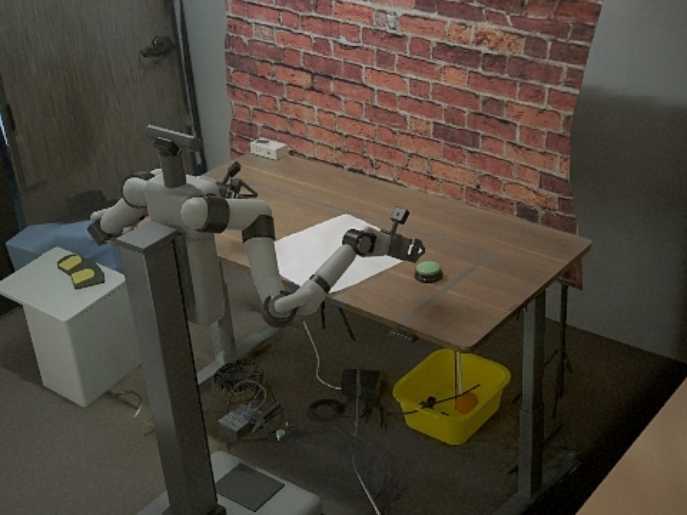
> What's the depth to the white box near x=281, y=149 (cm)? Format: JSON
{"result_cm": 397}
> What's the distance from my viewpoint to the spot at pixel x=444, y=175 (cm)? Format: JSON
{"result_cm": 355}
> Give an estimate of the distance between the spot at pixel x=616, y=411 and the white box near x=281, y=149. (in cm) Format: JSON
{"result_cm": 163}
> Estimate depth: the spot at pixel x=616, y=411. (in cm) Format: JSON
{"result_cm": 386}
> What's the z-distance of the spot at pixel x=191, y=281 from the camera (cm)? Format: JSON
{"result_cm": 279}
